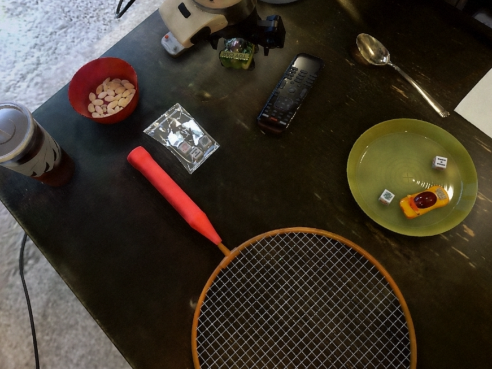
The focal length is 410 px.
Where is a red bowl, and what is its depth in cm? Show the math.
Pixel: (122, 70)
Edge pixels: (68, 90), (138, 90)
Size in the image = 138 - 68 = 70 px
Real size: about 12.1 cm
Distance = focal length * real size / size in the image = 410 * 12.1 / 70 = 70.9 cm
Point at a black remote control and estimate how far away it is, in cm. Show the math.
Pixel: (307, 69)
Edge pixels: (277, 84), (303, 101)
Size in the image = sqrt((303 - 277)^2 + (101 - 84)^2) = 31 px
Real size: about 5.3 cm
Distance = focal length * real size / size in the image = 410 * 5.3 / 31 = 70.1 cm
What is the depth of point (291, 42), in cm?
72.7
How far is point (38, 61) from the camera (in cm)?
125.5
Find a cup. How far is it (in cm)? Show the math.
Pixel: (9, 122)
Edge pixels: (6, 167), (28, 109)
Size in the image = sqrt((28 - 6)^2 + (167 - 109)^2) = 62 px
Real size: about 8.5 cm
Distance = focal length * real size / size in the image = 410 * 8.5 / 62 = 56.2 cm
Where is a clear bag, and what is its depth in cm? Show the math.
Pixel: (182, 127)
Edge pixels: (169, 150), (197, 122)
Size in the image = sqrt((197 - 169)^2 + (150 - 122)^2) = 40 px
Real size: about 6.6 cm
Distance = focal length * real size / size in the image = 410 * 6.6 / 40 = 67.7 cm
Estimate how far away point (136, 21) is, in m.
1.27
